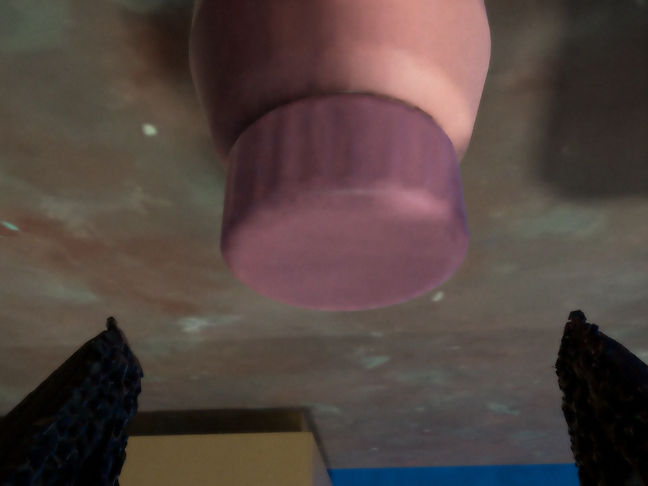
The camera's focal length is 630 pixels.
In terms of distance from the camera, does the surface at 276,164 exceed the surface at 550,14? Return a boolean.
false
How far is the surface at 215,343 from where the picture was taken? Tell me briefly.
72.2 centimeters from the camera.
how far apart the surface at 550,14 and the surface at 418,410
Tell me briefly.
I get 72.0 centimeters.
